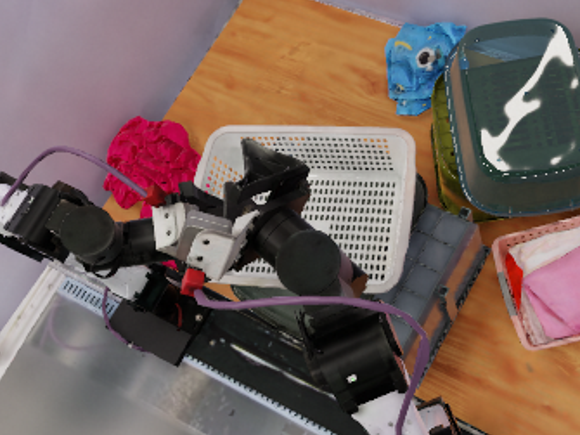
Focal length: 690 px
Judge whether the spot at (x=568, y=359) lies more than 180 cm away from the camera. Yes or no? No.
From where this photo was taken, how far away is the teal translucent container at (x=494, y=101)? About 110.6 cm.
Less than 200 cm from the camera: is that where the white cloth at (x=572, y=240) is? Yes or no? Yes.
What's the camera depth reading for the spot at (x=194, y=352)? About 137.8 cm.
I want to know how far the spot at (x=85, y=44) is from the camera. About 144.9 cm.
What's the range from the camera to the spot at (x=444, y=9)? About 143.8 cm.
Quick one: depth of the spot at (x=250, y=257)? About 70.6 cm.
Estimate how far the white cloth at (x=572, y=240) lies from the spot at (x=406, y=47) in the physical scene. About 56.7 cm.
